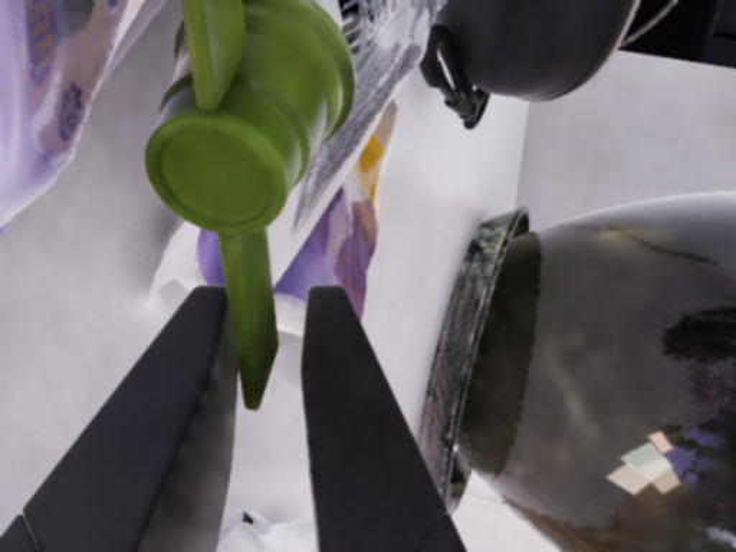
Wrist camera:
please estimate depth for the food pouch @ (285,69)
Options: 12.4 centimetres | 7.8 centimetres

7.8 centimetres

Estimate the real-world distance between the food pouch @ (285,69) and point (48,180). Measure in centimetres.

2.4 centimetres

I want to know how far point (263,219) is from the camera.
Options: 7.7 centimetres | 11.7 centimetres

7.7 centimetres

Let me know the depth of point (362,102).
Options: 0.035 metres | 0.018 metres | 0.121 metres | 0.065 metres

0.121 metres

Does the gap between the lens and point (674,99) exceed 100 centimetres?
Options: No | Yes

No

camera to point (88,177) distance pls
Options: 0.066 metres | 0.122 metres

0.122 metres

